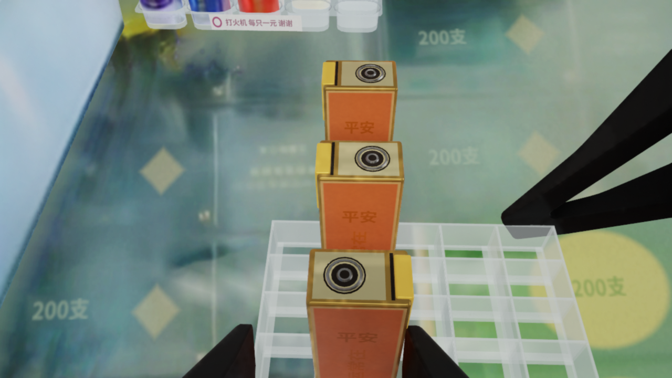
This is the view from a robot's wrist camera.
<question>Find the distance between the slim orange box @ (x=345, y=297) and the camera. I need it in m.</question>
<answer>0.086</answer>
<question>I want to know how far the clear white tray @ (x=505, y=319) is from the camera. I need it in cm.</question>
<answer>16.5</answer>
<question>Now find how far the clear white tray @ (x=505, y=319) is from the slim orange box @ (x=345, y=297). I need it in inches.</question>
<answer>3.9</answer>
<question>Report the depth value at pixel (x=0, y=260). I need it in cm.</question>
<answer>17.6</answer>
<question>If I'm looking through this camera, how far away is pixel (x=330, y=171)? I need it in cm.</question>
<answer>10.4</answer>
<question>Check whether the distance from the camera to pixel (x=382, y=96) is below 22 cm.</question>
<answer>yes</answer>
